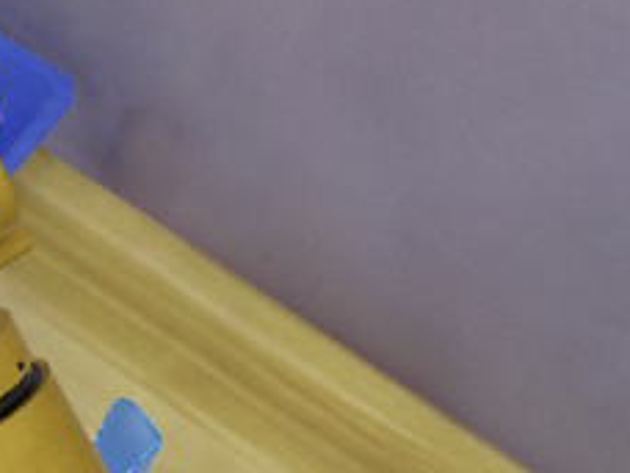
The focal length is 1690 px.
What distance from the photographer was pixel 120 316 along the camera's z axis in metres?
1.330

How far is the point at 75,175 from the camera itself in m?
1.389

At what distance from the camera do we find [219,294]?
53.57 inches

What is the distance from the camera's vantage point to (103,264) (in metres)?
1.351

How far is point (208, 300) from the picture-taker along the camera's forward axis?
4.448 feet

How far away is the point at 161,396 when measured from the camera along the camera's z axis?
130.2cm

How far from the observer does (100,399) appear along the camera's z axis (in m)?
1.289
